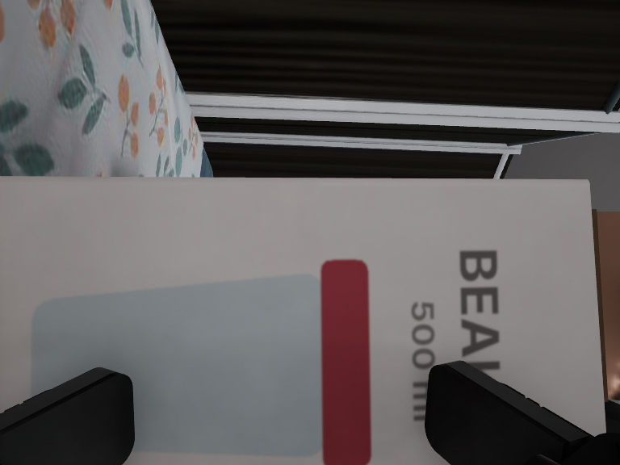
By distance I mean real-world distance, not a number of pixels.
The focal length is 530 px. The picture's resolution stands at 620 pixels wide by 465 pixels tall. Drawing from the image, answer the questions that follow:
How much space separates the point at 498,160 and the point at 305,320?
58.57 inches

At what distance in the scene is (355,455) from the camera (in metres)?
0.131

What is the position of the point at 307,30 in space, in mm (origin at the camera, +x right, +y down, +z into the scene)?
(-3, -337, 879)

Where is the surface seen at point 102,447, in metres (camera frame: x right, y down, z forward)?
(-0.044, 0.046, 0.112)

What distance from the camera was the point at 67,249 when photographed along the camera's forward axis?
0.413 feet

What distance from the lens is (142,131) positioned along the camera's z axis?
0.501m

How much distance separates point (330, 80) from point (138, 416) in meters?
0.891

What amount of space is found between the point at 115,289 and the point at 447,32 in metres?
0.870

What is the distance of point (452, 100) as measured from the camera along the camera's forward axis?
0.984 meters

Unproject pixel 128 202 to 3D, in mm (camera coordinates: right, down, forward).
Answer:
(-44, -7, 128)

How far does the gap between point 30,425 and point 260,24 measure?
864 mm

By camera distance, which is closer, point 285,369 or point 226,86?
point 285,369

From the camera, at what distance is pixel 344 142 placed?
1.458 metres

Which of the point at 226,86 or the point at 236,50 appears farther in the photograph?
the point at 226,86

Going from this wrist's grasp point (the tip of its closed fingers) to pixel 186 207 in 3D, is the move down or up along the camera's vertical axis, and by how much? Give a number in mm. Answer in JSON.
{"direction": "up", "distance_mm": 42}

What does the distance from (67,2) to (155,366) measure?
0.300m

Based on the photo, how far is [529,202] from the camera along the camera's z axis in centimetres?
13.9

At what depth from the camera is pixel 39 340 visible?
0.124 m

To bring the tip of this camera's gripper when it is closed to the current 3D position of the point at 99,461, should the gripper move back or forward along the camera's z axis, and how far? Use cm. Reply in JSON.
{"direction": "back", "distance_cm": 3.7}

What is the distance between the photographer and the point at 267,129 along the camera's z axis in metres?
1.314

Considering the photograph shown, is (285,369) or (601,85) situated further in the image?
(601,85)

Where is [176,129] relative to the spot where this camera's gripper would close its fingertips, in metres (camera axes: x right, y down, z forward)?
(-0.152, -0.159, 0.484)

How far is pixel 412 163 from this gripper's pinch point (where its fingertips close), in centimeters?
141.9

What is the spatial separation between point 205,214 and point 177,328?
2.9 cm

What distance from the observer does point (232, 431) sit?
0.128m

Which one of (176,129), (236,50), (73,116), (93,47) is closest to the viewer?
(73,116)

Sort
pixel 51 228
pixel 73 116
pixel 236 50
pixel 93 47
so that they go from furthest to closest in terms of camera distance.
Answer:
pixel 236 50
pixel 93 47
pixel 73 116
pixel 51 228
